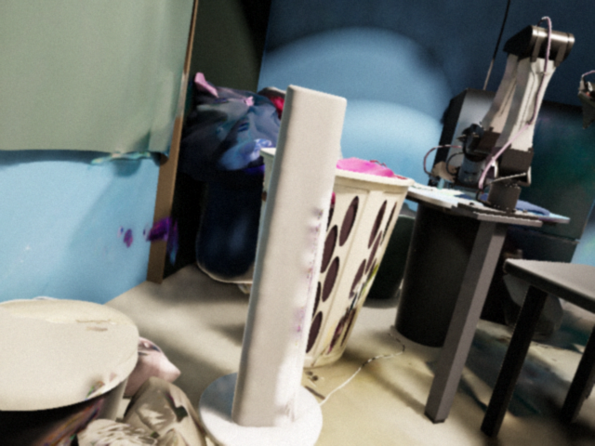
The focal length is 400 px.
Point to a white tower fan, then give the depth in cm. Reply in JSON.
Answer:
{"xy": [257, 415], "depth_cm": 85.4}

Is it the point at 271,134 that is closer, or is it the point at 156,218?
the point at 271,134

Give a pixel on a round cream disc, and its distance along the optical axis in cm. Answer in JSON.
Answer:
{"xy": [35, 383], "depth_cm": 64.2}

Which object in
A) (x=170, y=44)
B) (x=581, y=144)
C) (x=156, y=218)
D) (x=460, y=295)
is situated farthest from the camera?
(x=581, y=144)

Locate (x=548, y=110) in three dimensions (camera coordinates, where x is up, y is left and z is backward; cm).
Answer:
(45.8, -102.0, -162.5)

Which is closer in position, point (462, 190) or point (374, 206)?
point (374, 206)

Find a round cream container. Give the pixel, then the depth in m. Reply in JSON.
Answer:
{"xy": [78, 324], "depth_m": 0.833}

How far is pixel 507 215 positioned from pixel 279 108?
87.8cm

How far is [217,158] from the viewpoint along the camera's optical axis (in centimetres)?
136.1

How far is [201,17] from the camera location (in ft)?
4.565

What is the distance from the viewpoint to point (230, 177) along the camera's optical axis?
1.402 meters

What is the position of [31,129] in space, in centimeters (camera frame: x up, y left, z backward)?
(19.3, 54.9, -82.6)

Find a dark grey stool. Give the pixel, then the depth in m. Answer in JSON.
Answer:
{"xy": [573, 277], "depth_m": 0.962}

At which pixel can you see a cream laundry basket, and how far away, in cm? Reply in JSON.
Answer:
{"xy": [369, 208], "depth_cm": 101.7}

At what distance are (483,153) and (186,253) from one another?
1.216 metres

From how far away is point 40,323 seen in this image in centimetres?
81.0

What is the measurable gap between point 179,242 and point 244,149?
59.5 cm

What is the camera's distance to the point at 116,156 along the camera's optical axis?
1191 millimetres

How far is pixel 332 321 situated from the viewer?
3.647ft

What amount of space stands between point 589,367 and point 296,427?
2.780ft

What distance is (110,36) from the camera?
983 millimetres

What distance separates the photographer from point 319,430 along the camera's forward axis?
0.893 meters
